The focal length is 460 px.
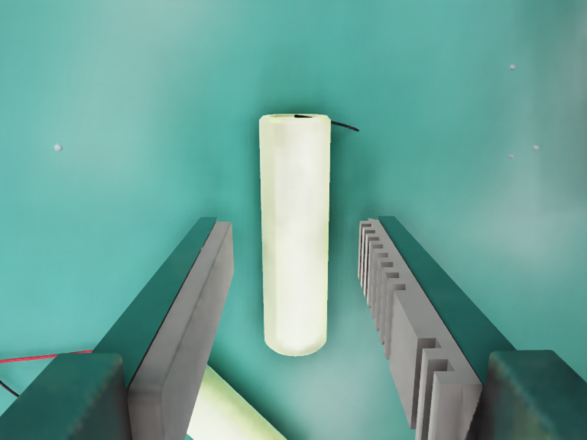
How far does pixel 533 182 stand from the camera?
105 millimetres

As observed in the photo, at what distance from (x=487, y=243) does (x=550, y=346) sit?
0.112 feet

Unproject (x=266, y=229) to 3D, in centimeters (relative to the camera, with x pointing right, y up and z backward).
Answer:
(-0.6, -0.2, -9.6)

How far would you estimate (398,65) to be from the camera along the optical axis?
0.10 metres

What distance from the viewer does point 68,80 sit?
0.10 m

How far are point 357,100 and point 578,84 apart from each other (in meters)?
0.05

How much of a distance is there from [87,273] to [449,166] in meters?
0.09

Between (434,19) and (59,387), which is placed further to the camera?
(434,19)

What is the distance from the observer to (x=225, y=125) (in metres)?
0.10

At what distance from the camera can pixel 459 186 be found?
106mm

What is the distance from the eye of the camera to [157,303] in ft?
0.19

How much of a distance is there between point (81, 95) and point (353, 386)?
0.313 feet

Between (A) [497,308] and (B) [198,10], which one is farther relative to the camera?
(A) [497,308]

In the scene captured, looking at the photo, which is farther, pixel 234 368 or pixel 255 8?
pixel 234 368

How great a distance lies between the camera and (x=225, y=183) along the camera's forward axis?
4.13 inches

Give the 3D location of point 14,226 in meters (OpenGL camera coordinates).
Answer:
(-0.065, -0.002, -0.108)

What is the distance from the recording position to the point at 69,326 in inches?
4.54
